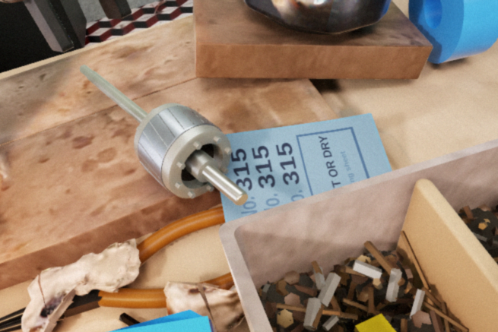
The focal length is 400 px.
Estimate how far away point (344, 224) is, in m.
0.15
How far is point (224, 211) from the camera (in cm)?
23.4
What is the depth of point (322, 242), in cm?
16.1
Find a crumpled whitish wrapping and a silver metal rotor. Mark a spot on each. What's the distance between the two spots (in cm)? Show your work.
Crumpled whitish wrapping: pixel (59, 286), depth ≈ 22.0 cm
Silver metal rotor: pixel (160, 147), depth ≈ 20.8 cm
Difference in the image plane ≈ 9.4 cm
Depth difference = 22.0 − 20.8 = 1.2 cm
Distance = √(difference in the image plane² + depth difference²) = √(9.4² + 1.2²) = 9.5 cm
